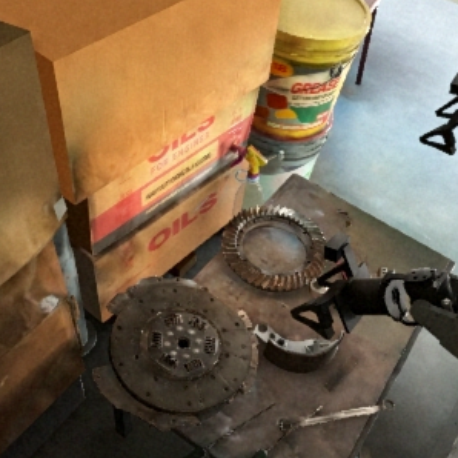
Prompt: What's the camera depth reading for the metal ring gear located at (263, 277)?
[A] 1.42 meters [B] 5.18 meters [C] 2.71 meters
Response: [A]

Prompt: Is the clutch plate located at (165, 378)'s width under 0.1 meters?
[A] Yes [B] No
Response: [B]

Prompt: The metal ring gear located at (263, 277) from the brake shoe located at (294, 357), distance?
[A] 0.24 meters [B] 0.42 meters
Response: [A]

Prompt: Give me the direct distance from the clutch plate located at (165, 378) to the clutch pressure plate located at (116, 389).
[A] 0.07 meters [B] 0.10 meters [C] 0.14 meters [D] 0.20 meters
Response: [B]

